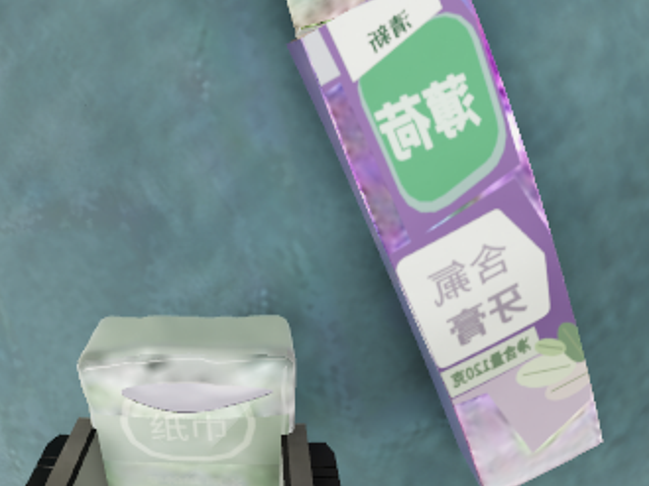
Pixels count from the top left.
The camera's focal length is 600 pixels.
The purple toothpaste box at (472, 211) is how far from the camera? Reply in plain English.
Maybe 7.0 inches.
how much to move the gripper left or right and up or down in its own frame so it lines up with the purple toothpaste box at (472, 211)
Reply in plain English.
You'd move 3.3 inches right and 2.3 inches up.
